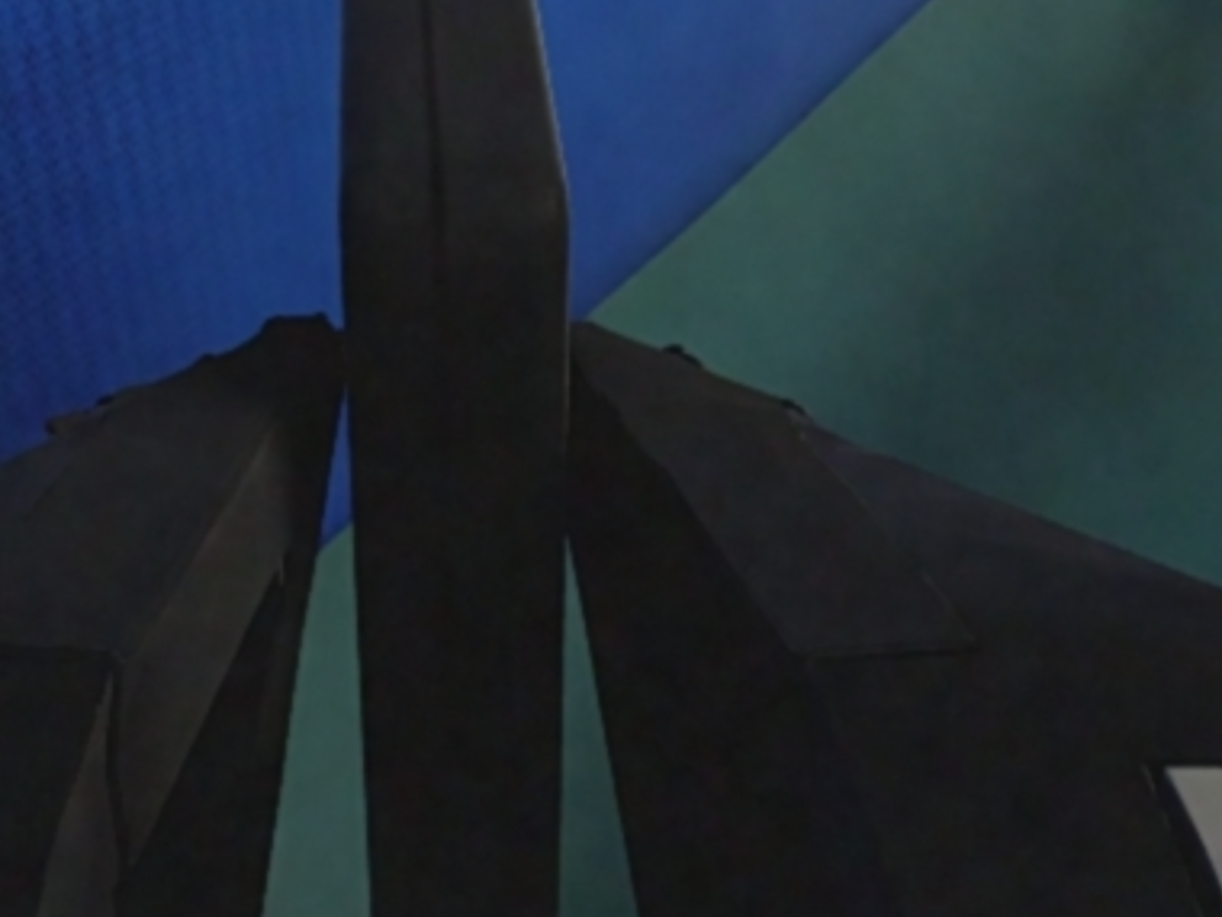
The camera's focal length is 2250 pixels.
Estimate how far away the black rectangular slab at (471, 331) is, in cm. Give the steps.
Real size ≈ 1.4 cm
Edges: (344, 331), (568, 331)
Apparent size = 568 − 344 = 224 px
Depth = focal length × real size / apparent size = 2250 × 1.4 / 224 = 14.1 cm
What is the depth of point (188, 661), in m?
0.111
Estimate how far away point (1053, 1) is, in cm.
63.0
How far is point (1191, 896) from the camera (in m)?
0.084
